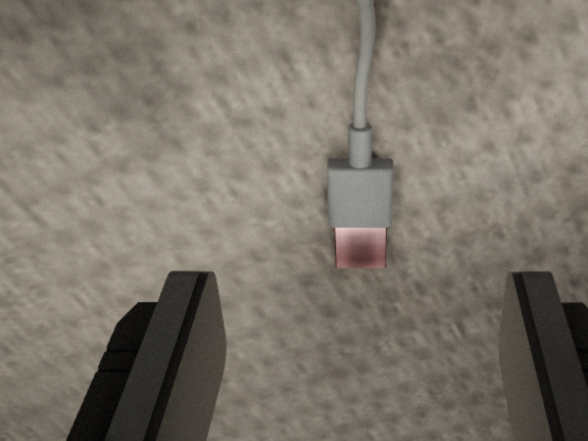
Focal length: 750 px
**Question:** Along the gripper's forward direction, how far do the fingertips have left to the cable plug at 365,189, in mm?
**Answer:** about 42 mm

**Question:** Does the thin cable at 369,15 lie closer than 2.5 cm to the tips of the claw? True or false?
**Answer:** false

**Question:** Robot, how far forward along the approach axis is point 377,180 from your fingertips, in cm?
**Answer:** about 4.2 cm

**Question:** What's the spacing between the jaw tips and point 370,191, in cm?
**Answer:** about 4.2 cm

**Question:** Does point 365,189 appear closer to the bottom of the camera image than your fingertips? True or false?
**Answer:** false

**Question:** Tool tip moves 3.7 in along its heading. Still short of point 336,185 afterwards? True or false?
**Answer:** false

